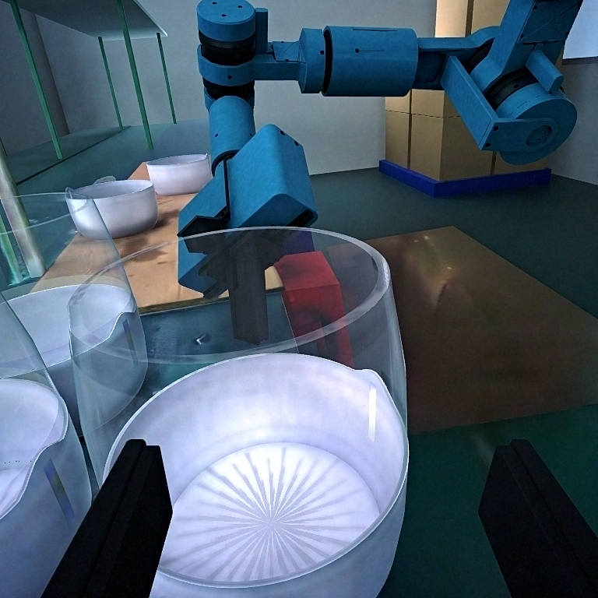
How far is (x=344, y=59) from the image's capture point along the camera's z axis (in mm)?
450

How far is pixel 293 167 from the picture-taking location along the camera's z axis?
1.174ft

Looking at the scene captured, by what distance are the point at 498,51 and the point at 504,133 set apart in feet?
0.287

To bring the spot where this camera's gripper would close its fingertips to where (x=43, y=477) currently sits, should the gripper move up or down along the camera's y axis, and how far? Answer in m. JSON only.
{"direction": "down", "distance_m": 0.052}

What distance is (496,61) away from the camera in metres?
0.440

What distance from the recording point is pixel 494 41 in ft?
1.445

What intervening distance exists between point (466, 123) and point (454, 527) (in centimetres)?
97.1

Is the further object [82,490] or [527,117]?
[527,117]

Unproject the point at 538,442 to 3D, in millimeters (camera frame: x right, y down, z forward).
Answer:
(694, 416, 1273)

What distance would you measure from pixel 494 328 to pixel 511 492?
74.86 inches

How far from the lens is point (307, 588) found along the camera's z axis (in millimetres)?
177

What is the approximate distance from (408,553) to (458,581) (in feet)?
0.374

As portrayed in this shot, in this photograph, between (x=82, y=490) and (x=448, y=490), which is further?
(x=448, y=490)

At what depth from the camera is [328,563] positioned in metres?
0.176

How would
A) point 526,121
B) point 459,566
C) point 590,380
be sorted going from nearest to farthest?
point 526,121 < point 459,566 < point 590,380

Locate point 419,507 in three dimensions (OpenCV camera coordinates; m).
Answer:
(0.305, 0.529, 1.115)

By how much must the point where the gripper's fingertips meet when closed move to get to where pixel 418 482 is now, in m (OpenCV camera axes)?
(0.315, 0.453, 1.082)

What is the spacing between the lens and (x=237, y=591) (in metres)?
0.171

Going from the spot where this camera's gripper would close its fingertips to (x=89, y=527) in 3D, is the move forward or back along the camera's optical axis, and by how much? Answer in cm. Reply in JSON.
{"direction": "back", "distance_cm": 2.3}

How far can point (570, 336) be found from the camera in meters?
1.727

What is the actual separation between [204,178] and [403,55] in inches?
30.02

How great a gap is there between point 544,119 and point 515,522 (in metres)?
0.437

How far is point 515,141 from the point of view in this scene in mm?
431

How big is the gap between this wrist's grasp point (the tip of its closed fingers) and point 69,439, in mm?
218

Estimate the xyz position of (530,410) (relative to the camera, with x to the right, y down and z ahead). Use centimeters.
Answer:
(72.9, 35.2, 138.2)

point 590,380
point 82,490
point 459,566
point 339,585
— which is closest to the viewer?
point 339,585
